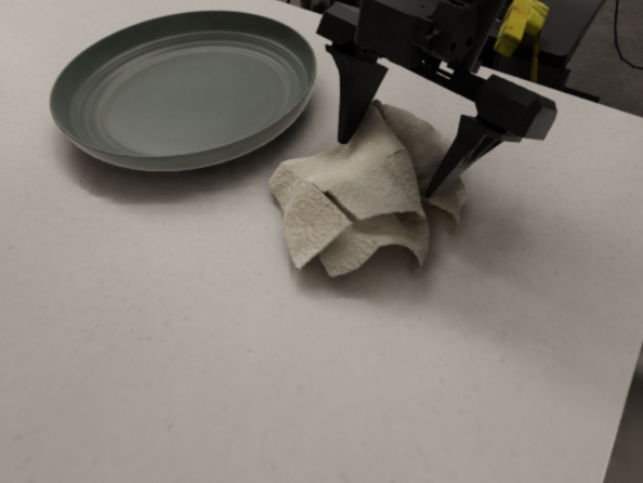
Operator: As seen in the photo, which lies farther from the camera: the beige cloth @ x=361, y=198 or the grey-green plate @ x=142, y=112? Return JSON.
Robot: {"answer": "grey-green plate"}
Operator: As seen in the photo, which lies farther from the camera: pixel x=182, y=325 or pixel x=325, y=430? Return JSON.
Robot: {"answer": "pixel x=182, y=325"}
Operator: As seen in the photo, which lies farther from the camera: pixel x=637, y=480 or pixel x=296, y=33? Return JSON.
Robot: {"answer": "pixel x=296, y=33"}
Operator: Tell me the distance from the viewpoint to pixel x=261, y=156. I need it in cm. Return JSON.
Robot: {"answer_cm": 45}
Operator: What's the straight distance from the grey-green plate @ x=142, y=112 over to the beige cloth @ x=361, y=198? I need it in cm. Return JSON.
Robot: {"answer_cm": 27}
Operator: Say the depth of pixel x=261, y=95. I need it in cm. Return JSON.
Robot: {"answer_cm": 50}
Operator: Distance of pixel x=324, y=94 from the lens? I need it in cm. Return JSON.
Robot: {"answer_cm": 51}
